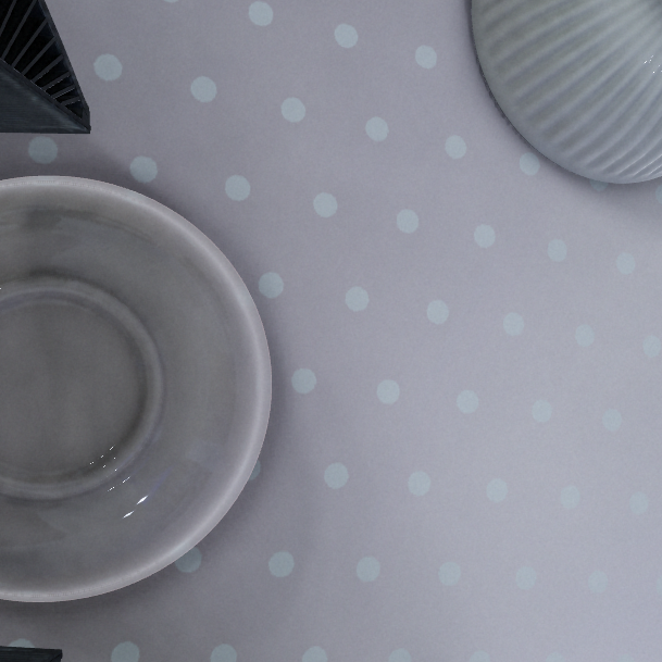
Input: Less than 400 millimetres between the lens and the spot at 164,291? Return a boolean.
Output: true
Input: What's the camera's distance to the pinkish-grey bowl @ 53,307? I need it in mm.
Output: 183 millimetres
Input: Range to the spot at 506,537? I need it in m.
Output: 0.287 metres
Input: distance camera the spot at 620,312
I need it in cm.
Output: 30.6 centimetres
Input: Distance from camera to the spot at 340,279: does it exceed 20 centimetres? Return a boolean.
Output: true
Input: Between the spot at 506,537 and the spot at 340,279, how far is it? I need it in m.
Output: 0.112 metres
